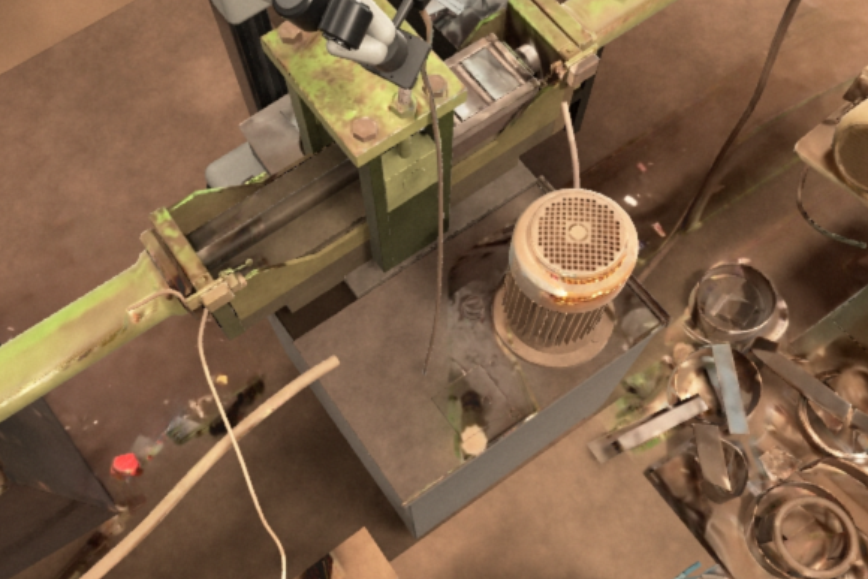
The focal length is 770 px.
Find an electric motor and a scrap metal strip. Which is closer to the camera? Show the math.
Electric motor: pixel (545, 316), depth: about 138.4 cm
Scrap metal strip: pixel (639, 431), depth: about 213.6 cm
Comparison: 138.4 < 213.6
Closer to the camera: electric motor
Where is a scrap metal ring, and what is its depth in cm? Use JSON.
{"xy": [849, 457], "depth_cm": 207.7}
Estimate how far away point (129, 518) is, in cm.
219.9
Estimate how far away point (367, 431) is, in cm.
154.4
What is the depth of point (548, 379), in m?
1.557
